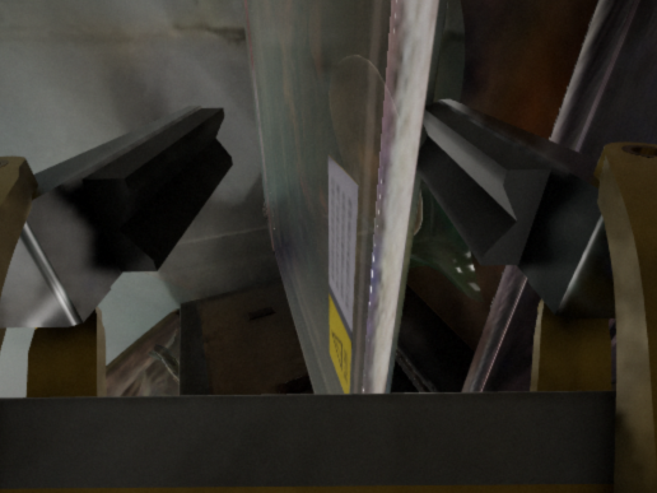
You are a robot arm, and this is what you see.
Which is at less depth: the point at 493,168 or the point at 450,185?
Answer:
point at 493,168
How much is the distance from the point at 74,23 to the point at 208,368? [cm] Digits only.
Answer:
54.0
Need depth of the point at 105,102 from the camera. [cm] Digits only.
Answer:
53.3
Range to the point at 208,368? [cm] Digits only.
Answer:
52.7
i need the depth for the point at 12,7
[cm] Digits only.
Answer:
43.6
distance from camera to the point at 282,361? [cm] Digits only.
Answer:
52.8
